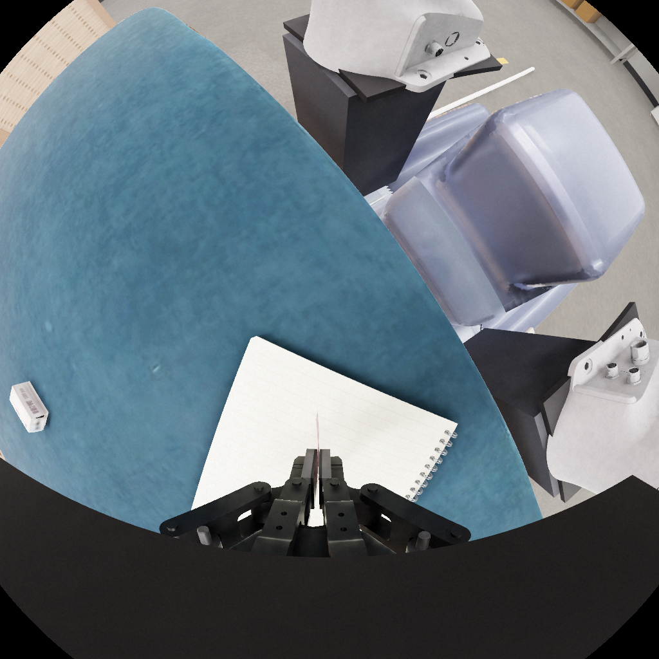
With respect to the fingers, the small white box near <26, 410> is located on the left.
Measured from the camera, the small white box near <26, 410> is twenty centimetres away.
